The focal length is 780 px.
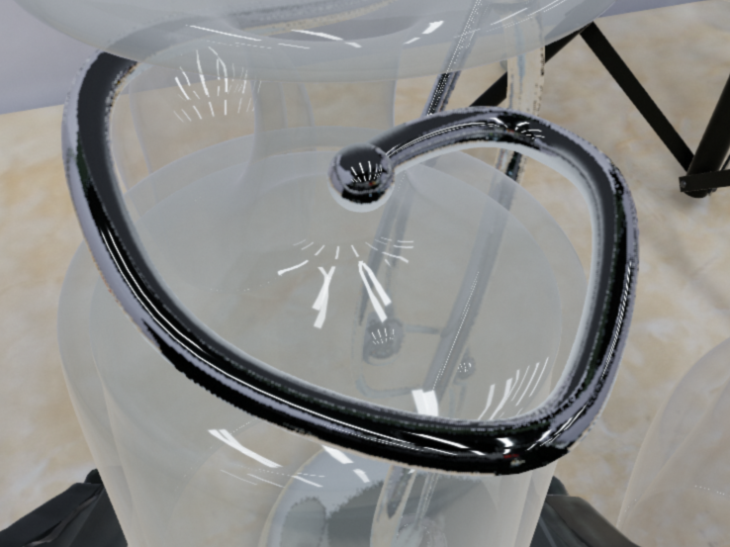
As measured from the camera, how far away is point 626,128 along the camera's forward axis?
2.058 feet

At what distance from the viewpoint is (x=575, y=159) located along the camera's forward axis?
0.074m

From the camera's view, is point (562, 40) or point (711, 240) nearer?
point (562, 40)

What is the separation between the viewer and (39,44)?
0.608 meters

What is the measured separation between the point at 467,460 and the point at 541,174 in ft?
1.824

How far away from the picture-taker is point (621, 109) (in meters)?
0.644

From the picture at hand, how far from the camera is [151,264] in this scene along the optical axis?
6.1cm

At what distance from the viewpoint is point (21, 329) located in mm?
480

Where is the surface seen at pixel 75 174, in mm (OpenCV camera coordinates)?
(-23, -8, 62)

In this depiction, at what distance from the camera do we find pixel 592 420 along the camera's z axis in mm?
57

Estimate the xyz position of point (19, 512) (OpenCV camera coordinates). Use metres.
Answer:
(-0.179, 0.124, 0.400)

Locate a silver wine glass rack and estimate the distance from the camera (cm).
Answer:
(158, 318), 5.8 cm

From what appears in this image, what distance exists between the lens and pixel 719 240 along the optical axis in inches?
21.35

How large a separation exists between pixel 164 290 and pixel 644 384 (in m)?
0.444

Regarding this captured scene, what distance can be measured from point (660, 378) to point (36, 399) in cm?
36.8
